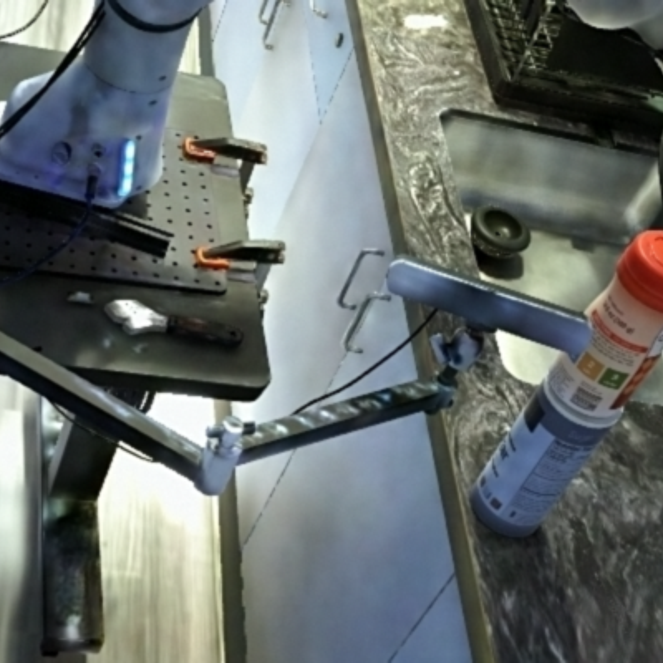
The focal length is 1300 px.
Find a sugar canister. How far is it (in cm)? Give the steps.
Position in the image: (527, 451)
Edge pixels: (505, 436), (573, 480)
Apparent span = sqrt((573 - 505)**2 + (480 - 436)**2) = 81 px
Actual span ~ 7.4 cm
Depth = focal length * actual span / apparent span = 1300 * 7.4 / 81 = 118.8 cm
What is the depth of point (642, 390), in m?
1.73
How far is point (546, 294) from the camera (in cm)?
182.4
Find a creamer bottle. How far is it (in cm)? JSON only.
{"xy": [633, 327], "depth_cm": 108.5}
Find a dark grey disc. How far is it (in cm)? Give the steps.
Position in the image: (498, 224)
Edge pixels: (471, 232), (530, 232)
Apparent span = 530 - 471 = 59 px
Actual span ~ 8.7 cm
Depth = focal length * actual span / apparent span = 1300 * 8.7 / 59 = 191.7 cm
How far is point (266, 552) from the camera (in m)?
1.95
